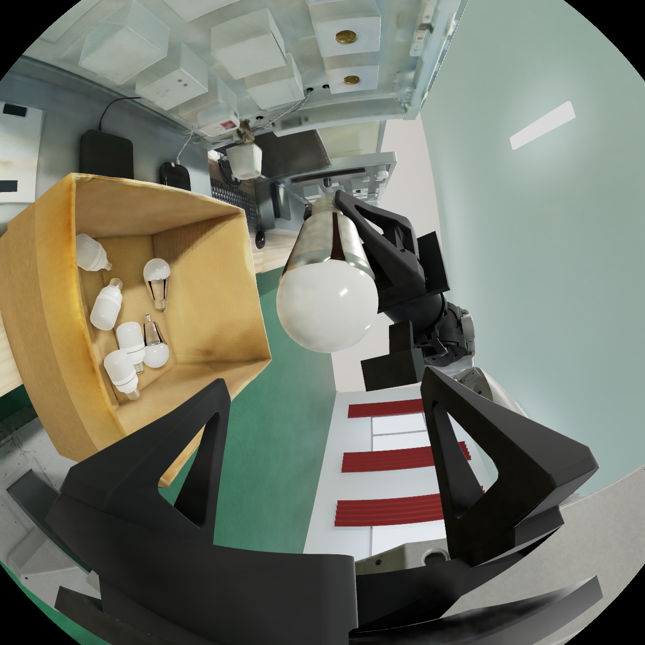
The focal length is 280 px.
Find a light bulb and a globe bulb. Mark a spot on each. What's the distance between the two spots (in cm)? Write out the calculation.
Light bulb: at (323, 300), depth ≈ 13.3 cm
Globe bulb: at (158, 273), depth ≈ 48.3 cm
Difference in the image plane ≈ 34.0 cm
Depth difference = 48.3 - 13.3 = 35.0 cm
Straight-line distance = sqrt(difference in the image plane^2 + depth difference^2) = sqrt(34.0^2 + 35.0^2) = 48.8 cm
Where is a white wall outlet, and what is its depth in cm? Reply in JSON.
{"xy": [172, 72], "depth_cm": 23.2}
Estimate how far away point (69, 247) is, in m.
0.146
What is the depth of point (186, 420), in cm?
7.8
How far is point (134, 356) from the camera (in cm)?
41.6
